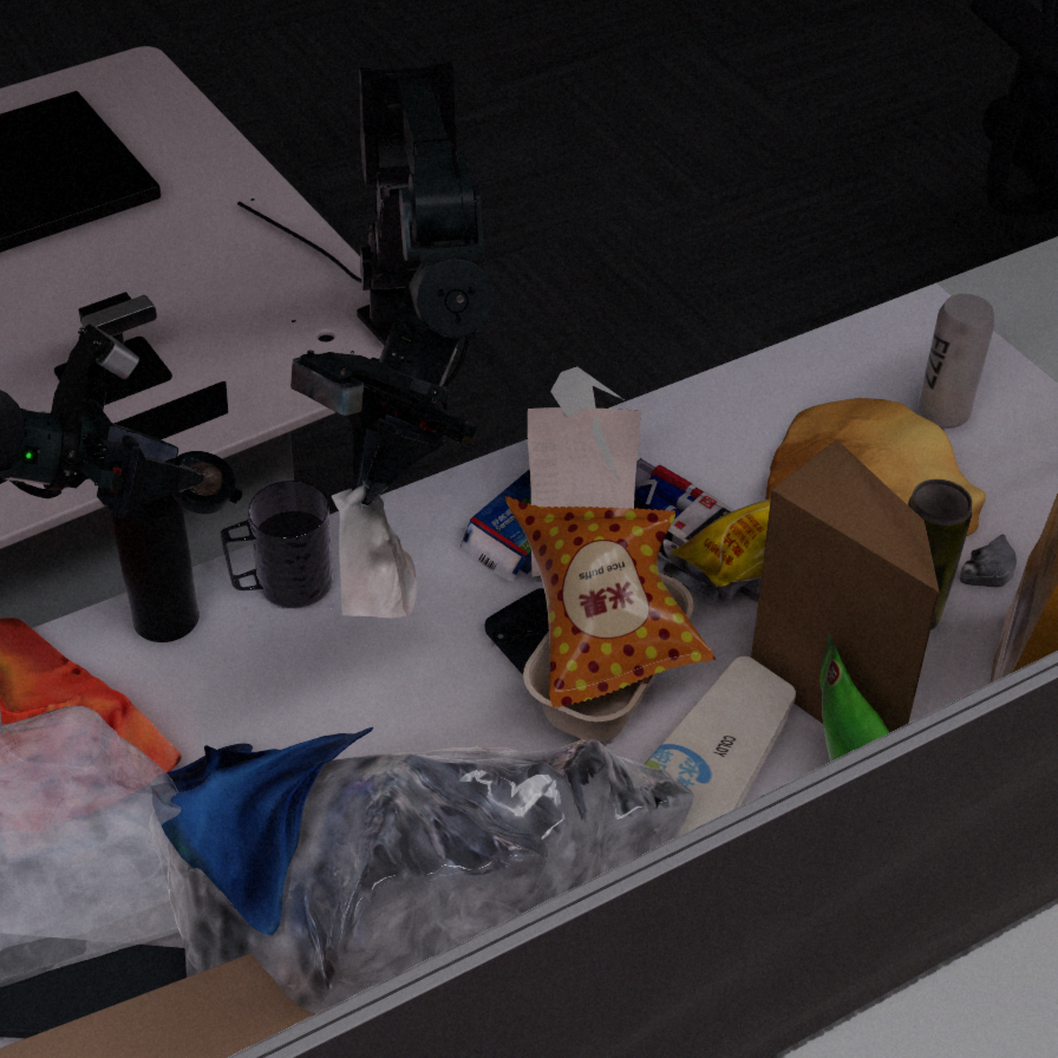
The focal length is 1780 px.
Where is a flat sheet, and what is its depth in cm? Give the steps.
Pixel: (596, 443)
Opposite edges: (528, 438), (638, 438)
Apparent span = 638 - 528 = 110 px
Real span: about 11.1 cm
Distance = focal length * real span / apparent span = 1780 * 11.1 / 110 = 179.6 cm
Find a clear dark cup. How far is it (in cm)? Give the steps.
Pixel: (291, 541)
Opposite edges: (272, 484), (281, 606)
Apparent span = sqrt((281 - 272)^2 + (606 - 484)^2) = 122 px
Real span: about 12.0 cm
Distance = focal length * real span / apparent span = 1780 * 12.0 / 122 = 175.1 cm
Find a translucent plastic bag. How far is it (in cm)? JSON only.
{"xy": [39, 854], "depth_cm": 140.5}
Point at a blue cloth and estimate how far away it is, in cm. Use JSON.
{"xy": [242, 846], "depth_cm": 137.9}
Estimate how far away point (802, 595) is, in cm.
154.7
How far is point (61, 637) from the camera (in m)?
1.705
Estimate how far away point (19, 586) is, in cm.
206.5
